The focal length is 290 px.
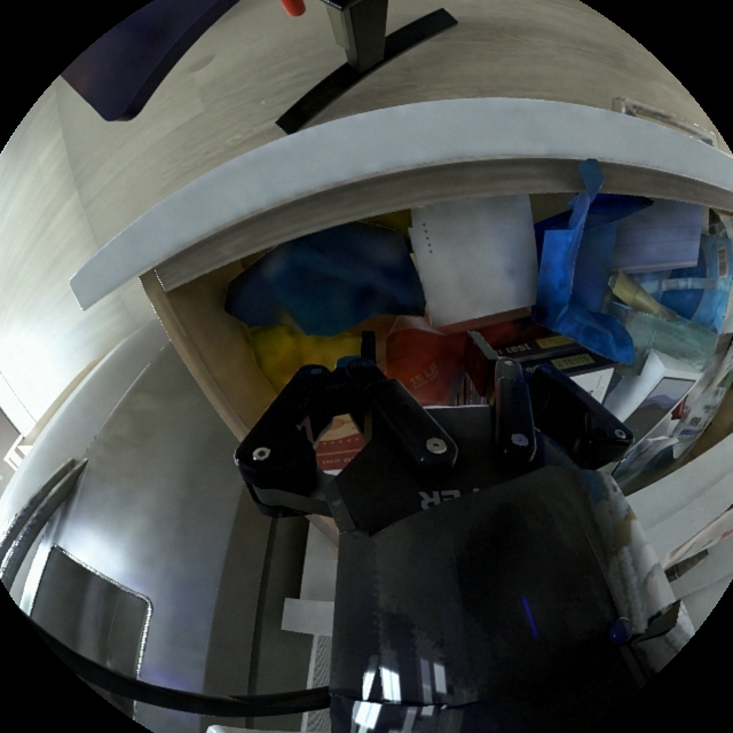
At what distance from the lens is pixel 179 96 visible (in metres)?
0.515

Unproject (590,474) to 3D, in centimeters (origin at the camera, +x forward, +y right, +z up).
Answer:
(4.1, 4.2, -2.0)

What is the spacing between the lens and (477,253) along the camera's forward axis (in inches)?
5.88

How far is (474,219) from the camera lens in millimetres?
139

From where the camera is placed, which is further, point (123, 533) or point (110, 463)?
point (110, 463)

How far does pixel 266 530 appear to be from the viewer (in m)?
0.281

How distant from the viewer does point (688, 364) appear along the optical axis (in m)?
0.148

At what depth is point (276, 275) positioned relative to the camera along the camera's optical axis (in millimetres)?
140

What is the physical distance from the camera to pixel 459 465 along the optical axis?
7.6cm

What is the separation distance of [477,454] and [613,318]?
146 mm

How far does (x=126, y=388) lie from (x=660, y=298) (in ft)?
3.030

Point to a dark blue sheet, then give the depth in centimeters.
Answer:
[329,293], 15.0 centimeters

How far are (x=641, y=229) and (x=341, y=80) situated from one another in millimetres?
794

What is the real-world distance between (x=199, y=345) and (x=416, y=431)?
0.129 meters

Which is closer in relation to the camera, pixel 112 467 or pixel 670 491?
pixel 670 491

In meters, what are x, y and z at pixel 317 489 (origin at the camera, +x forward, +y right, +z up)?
(0.077, -0.014, -0.035)

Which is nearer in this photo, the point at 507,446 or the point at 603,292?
the point at 507,446

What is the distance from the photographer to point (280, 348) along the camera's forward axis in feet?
0.630
